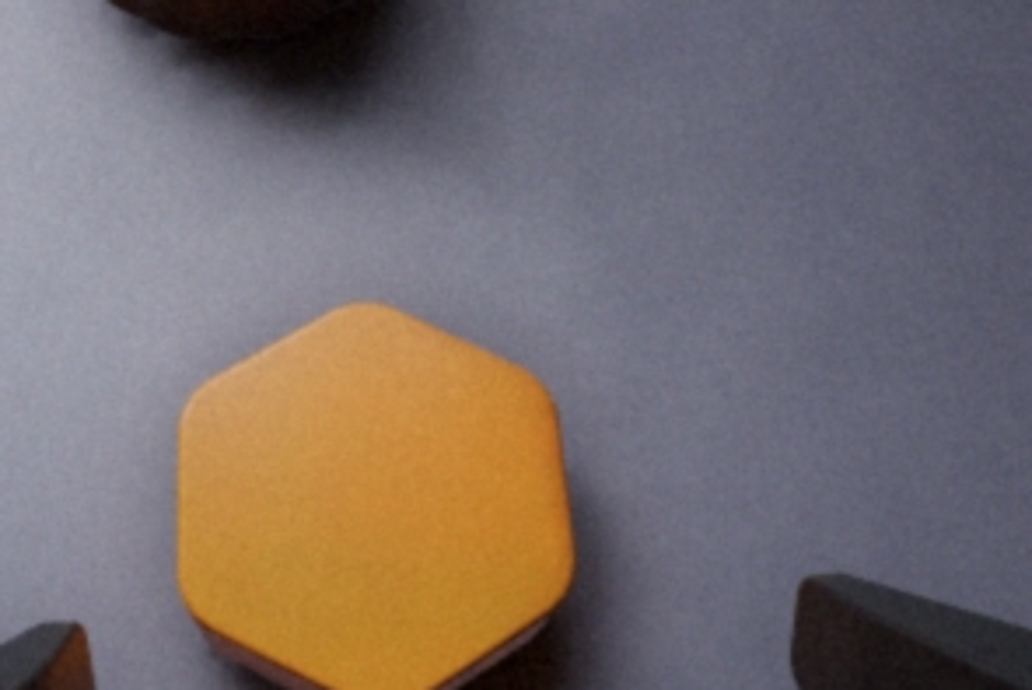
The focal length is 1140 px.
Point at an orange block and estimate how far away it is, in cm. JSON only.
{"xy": [386, 579], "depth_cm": 13.1}
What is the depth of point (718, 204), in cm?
17.4
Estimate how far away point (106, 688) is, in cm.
13.9
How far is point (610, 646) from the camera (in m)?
0.144
